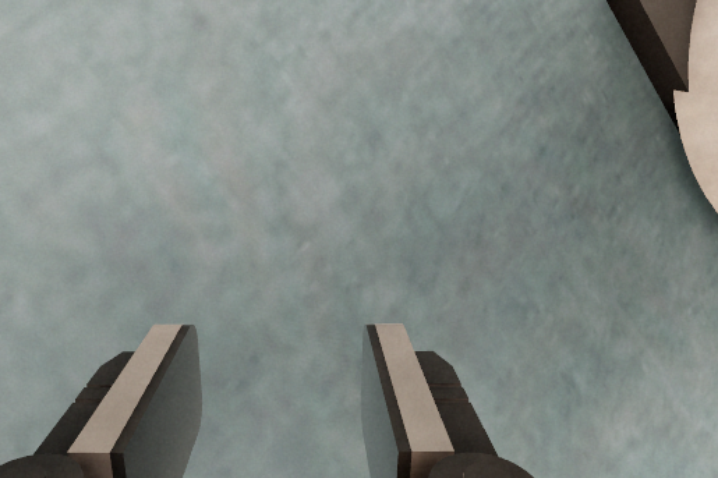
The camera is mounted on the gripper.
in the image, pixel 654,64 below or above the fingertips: Above
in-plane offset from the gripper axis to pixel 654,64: Right by 141mm, then up by 56mm
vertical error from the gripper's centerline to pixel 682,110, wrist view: Up by 39mm
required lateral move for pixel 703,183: Right
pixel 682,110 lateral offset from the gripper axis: Right by 152mm
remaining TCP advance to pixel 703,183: 132mm
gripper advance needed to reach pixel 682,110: 136mm
